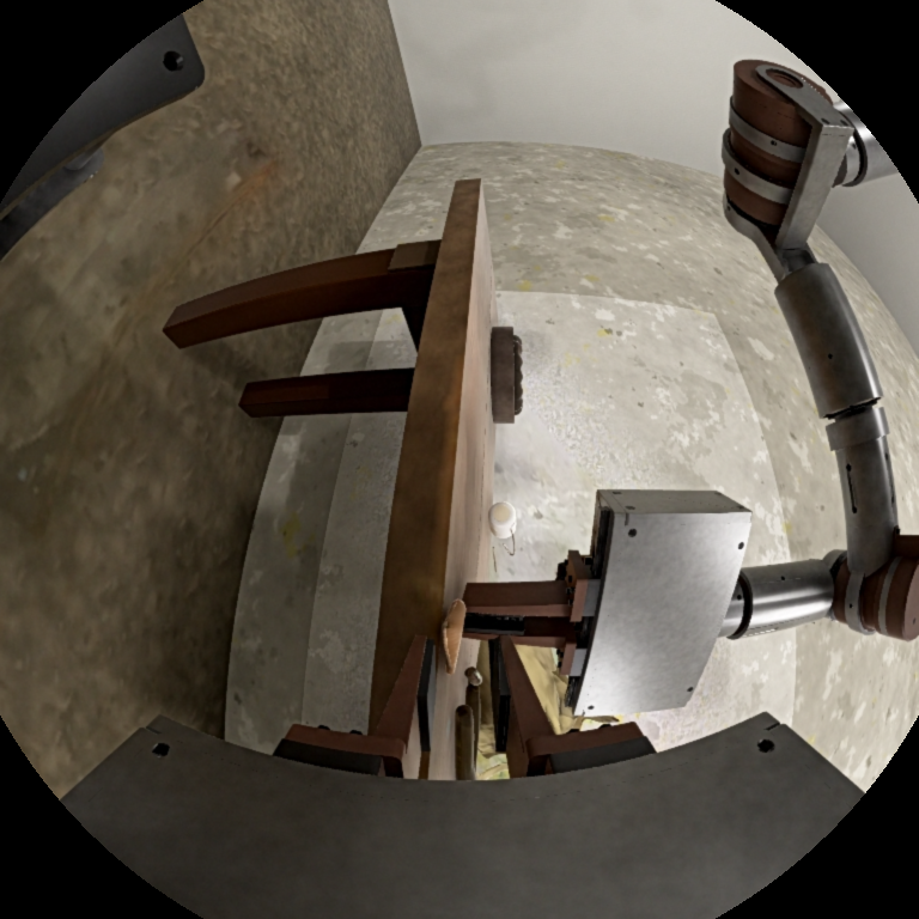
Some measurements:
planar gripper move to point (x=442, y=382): 0.012 meters to the left, 0.123 meters up
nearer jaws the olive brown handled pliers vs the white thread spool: The olive brown handled pliers
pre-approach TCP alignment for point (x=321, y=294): 0.154 meters to the left, 0.254 meters up
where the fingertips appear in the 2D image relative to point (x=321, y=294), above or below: Below
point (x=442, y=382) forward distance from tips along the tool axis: 0.100 meters
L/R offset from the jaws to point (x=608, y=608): 0.076 meters to the right
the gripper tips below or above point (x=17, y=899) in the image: Above
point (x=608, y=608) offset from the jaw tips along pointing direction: 0.044 meters
